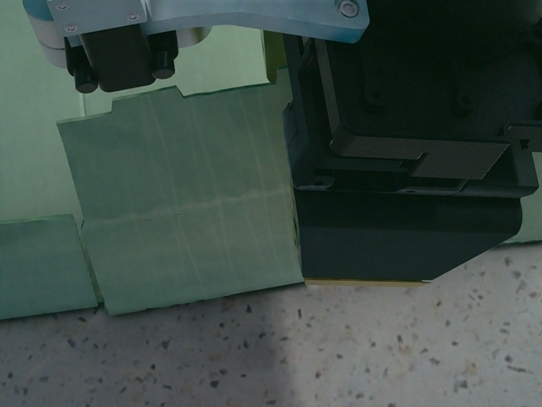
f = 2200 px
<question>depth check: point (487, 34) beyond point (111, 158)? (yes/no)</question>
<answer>No</answer>
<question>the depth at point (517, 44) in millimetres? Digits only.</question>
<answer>523</answer>
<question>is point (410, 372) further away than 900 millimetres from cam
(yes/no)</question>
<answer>No</answer>
